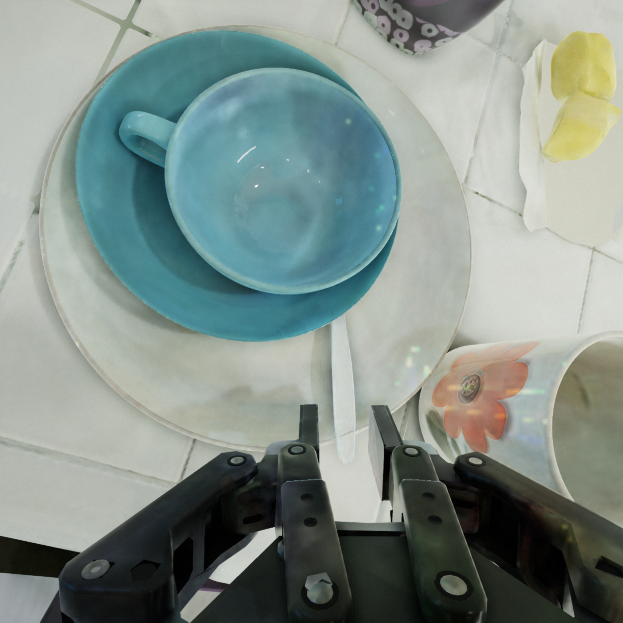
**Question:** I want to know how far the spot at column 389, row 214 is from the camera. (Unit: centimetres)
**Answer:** ~19.8 cm

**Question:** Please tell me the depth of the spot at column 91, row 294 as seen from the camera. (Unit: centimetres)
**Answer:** ~20.4 cm

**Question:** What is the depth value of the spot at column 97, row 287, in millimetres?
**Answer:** ~208 mm

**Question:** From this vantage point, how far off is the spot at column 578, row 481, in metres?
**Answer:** ~0.223 m

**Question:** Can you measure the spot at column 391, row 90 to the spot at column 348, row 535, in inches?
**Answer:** ~9.1 in

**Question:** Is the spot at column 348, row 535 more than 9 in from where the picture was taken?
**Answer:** no

